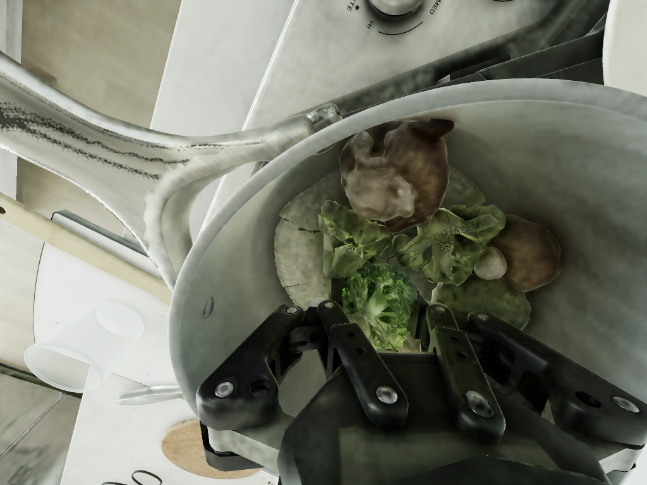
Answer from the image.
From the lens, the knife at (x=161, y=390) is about 32.7 cm away.
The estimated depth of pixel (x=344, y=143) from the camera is 14.3 cm.
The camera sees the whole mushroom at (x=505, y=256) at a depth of 14.0 cm.
